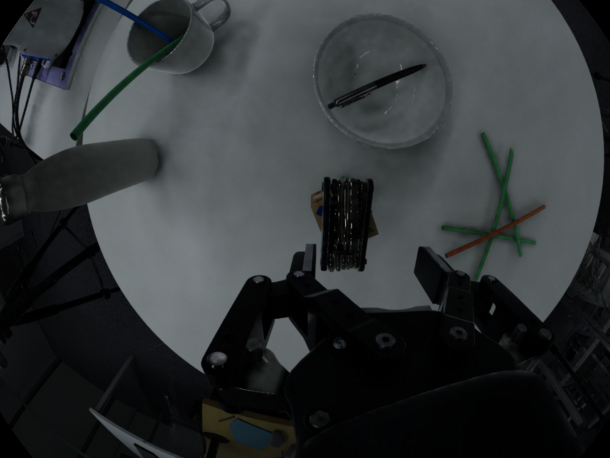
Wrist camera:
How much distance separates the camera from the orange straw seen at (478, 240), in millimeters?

320

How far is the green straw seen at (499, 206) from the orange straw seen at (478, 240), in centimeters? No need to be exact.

7

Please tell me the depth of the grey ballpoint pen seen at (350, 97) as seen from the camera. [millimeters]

225

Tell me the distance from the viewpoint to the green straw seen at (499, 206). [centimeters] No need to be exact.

31

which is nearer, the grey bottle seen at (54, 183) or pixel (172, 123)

grey bottle seen at (54, 183)

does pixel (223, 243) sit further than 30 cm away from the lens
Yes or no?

Yes.

